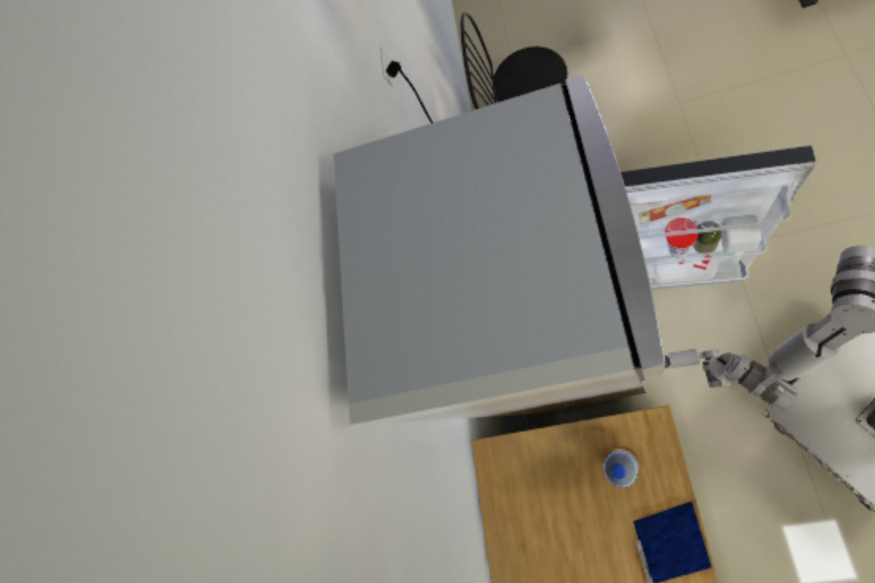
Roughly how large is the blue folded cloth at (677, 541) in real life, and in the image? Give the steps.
Actual size ≈ 17.4 cm
Edge pixels: (639, 553), (702, 534)
Size in the image = √((702 - 639)² + (553 - 534)²) = 66 px
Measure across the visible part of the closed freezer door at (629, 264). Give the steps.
Actual size ≈ 58.2 cm
Edge pixels: (580, 75), (660, 379)
Size in the image = √((660 - 580)² + (379 - 75)²) = 314 px
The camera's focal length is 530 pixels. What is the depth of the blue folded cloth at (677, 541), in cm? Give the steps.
Depth = focal length · actual size / size in the image = 530 · 17.4 / 66 = 139.7 cm
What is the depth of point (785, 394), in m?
1.230
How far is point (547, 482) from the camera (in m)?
1.552
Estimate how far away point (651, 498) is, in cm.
146.7
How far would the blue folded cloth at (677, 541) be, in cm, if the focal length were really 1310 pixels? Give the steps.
Depth = focal length · actual size / size in the image = 1310 · 17.4 / 66 = 345.4 cm
